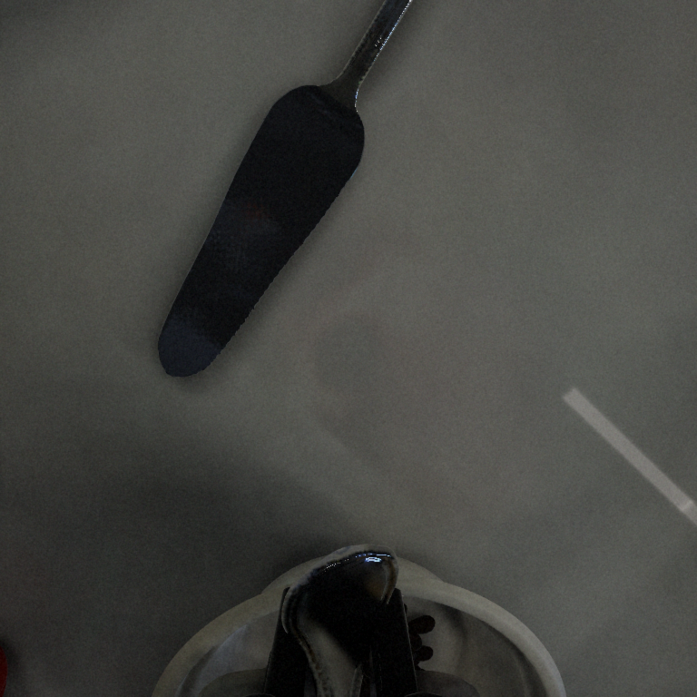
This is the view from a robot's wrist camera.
Question: Give me the range from the camera to the spoon seen at x=349, y=580. I need it in centimeters. Roughly is fine.
Answer: 11 cm

Question: Along the viewing direction, how far away is point x=362, y=432, in centimeters? Roughly is fine.
Answer: 26 cm

Question: Camera distance of point x=299, y=371, in centimeters? Roughly is fine.
Answer: 25 cm

Question: From this vantage point, how far off is point x=117, y=290, in centimeters? Roughly is fine.
Answer: 24 cm

Question: What's the distance between point x=299, y=371 and the spoon seen at x=349, y=580, in centimeters? Roughly is fine.
Answer: 14 cm

